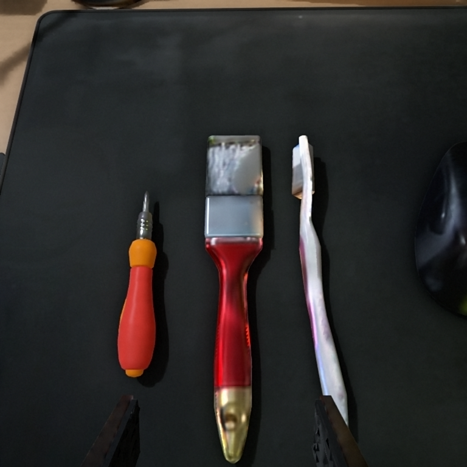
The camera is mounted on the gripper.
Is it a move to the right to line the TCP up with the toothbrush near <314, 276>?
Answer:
yes
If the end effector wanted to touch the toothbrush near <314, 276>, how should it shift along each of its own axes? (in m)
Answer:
right: 0.051 meters, up: 0.031 meters and forward: 0.093 meters
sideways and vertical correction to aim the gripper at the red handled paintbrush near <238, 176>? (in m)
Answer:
right: 0.006 meters and up: 0.090 meters
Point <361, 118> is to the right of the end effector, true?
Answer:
yes
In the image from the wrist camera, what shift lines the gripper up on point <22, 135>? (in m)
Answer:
left: 0.151 meters and up: 0.119 meters
